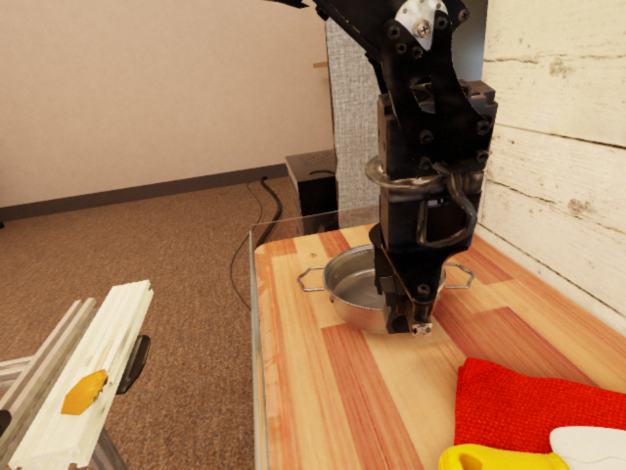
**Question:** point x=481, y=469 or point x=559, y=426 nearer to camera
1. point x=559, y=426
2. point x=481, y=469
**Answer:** 2

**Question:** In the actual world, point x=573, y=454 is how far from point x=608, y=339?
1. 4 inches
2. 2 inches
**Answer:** 1

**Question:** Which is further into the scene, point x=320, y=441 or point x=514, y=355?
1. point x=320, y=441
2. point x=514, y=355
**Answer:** 2

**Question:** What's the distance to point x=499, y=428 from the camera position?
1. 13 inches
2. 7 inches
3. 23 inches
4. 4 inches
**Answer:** 2

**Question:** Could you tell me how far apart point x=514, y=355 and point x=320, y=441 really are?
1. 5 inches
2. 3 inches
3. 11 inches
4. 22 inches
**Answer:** 1

